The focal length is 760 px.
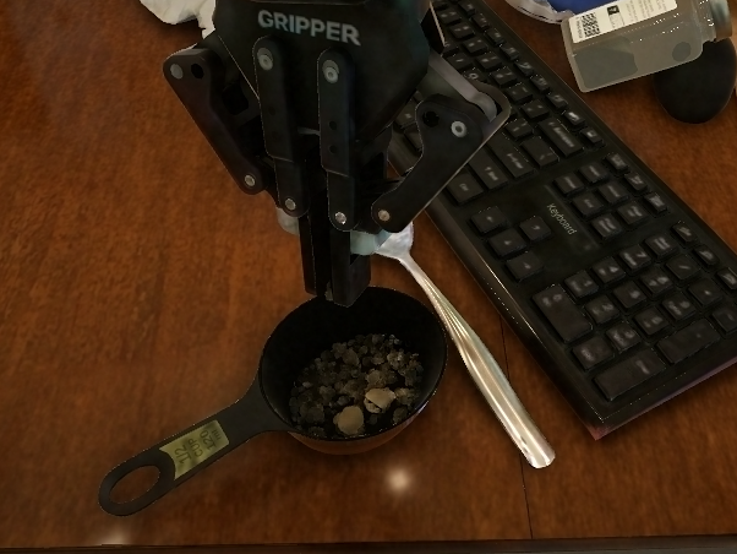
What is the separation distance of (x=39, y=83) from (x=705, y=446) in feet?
1.581

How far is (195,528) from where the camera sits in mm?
357

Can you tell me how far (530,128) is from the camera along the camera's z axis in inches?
19.35

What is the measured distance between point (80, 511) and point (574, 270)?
0.285 m

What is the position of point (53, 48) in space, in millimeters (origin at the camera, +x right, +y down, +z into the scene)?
(-228, -165, 558)

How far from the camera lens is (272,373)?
37.8 centimetres

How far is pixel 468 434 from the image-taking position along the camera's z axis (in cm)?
38.8

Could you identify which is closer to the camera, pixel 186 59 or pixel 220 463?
pixel 186 59

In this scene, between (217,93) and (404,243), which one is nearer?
(217,93)

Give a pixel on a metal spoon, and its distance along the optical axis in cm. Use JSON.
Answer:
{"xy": [539, 447], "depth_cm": 38.0}

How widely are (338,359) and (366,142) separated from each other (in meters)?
0.168

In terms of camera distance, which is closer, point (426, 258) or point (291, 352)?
point (291, 352)

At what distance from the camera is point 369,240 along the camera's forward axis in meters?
0.286

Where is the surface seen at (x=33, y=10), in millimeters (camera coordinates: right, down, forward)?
(-253, -202, 584)

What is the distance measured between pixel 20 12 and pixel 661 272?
49.7cm

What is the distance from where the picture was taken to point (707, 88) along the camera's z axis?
52.3cm

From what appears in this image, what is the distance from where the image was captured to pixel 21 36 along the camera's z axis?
22.24 inches

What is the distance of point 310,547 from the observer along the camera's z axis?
35.6 centimetres
